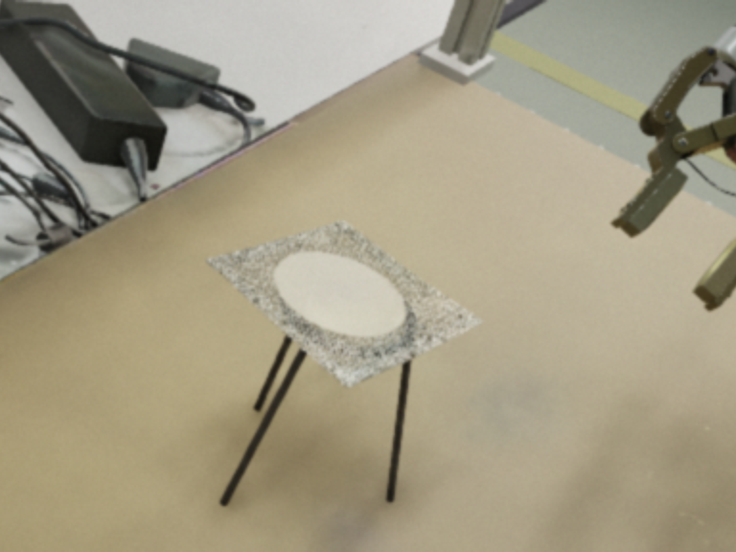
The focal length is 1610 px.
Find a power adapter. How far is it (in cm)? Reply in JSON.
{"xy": [37, 56], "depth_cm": 133.4}
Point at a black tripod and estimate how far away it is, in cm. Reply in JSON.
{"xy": [248, 453], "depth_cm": 96.5}
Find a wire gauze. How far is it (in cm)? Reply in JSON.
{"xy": [321, 292], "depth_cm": 96.4}
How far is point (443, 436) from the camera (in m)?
1.115
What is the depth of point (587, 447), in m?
1.158
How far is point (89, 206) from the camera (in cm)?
121.4
